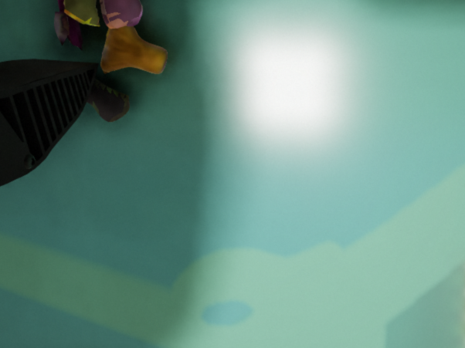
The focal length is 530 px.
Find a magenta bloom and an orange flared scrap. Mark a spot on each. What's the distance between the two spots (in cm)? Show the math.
Magenta bloom: at (72, 30), depth ≈ 17.2 cm
Orange flared scrap: at (154, 58), depth ≈ 16.5 cm
Gap across the image ≈ 3.0 cm
Depth gap = 17.2 − 16.5 = 0.7 cm
Straight-line distance = √(gap across the image² + depth gap²) = √(3.0² + 0.7²) = 3.1 cm
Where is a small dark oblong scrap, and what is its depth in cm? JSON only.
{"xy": [110, 108], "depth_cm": 17.2}
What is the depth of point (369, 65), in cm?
16.5
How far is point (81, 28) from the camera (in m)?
0.175
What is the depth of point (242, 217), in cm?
18.0
